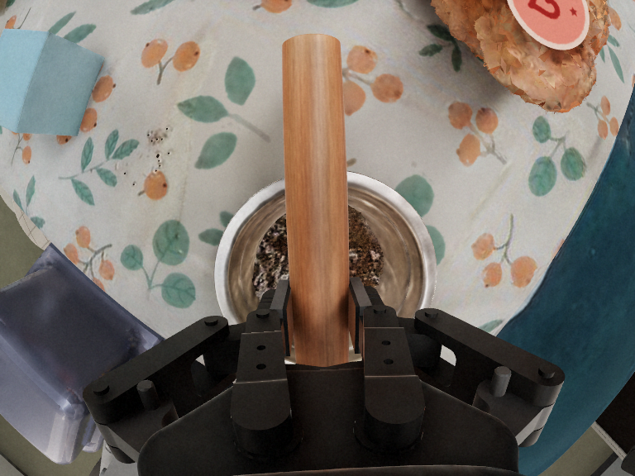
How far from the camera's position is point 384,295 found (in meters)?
0.216

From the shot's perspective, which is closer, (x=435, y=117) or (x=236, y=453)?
(x=236, y=453)

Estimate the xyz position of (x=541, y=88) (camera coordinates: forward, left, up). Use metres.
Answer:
(0.118, -0.112, 0.075)

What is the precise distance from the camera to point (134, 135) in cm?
20.2

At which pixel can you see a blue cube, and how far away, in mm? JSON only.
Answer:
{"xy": [42, 60], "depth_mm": 126}

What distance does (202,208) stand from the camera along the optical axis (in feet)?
0.707

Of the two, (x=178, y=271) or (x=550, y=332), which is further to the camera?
(x=550, y=332)

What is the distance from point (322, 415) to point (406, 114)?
19.9cm

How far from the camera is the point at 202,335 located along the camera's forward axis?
96 mm

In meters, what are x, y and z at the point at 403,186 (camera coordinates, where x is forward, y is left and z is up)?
(0.215, -0.060, 0.036)

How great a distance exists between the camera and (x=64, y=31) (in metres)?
0.177

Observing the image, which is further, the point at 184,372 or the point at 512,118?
the point at 512,118

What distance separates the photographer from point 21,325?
0.248 meters

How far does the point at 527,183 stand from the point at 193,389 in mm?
265

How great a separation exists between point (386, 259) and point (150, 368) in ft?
0.562

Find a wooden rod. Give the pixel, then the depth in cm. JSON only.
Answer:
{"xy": [315, 178], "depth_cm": 12.2}

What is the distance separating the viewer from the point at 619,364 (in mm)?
272

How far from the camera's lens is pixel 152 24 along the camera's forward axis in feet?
0.599

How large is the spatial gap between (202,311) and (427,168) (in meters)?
0.202
